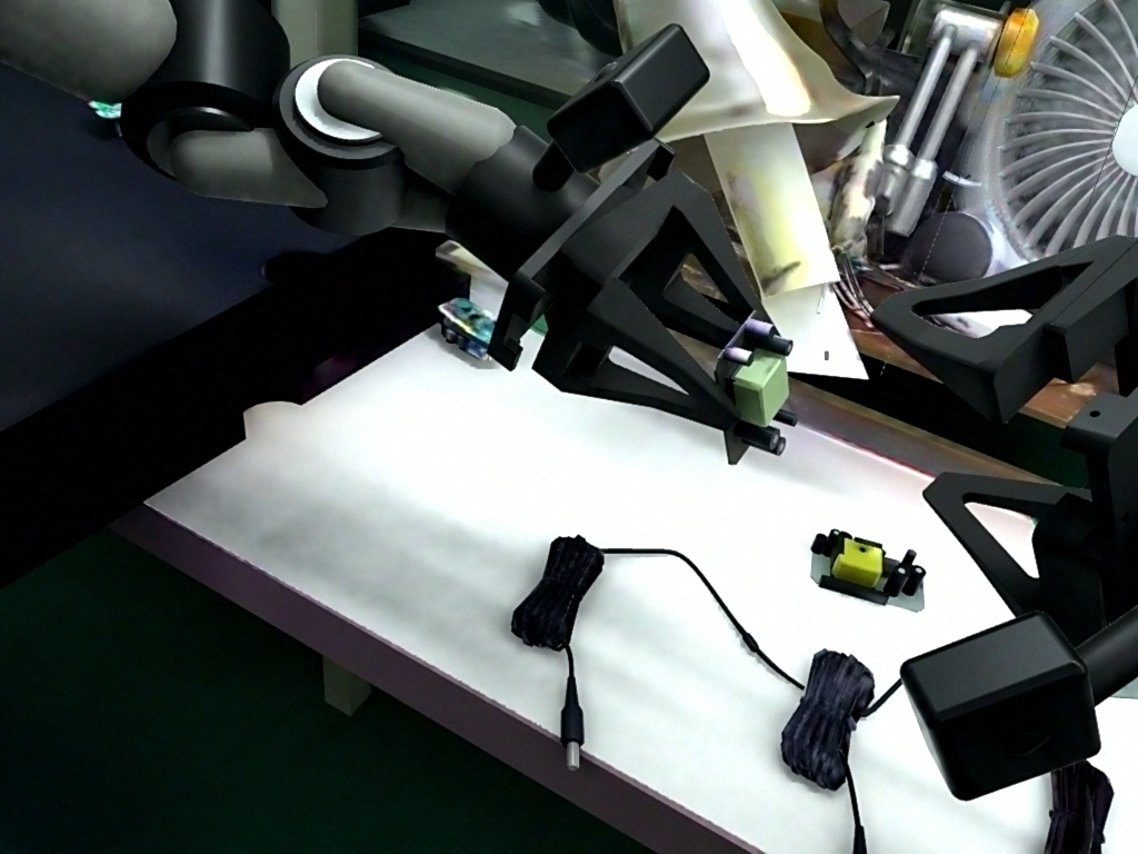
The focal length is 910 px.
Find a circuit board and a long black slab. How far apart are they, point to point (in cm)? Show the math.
Circuit board: at (862, 576), depth ≈ 51.4 cm
Long black slab: at (292, 381), depth ≈ 57.6 cm
Offset in the image plane ≈ 36.0 cm
Depth offset = 57.6 − 51.4 = 6.2 cm
Straight-line distance = √(offset in the image plane² + depth offset²) = √(36.0² + 6.2²) = 36.5 cm
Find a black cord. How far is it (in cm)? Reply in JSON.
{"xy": [567, 557], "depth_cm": 49.5}
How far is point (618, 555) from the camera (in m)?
0.518
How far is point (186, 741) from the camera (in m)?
1.187
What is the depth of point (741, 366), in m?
0.367
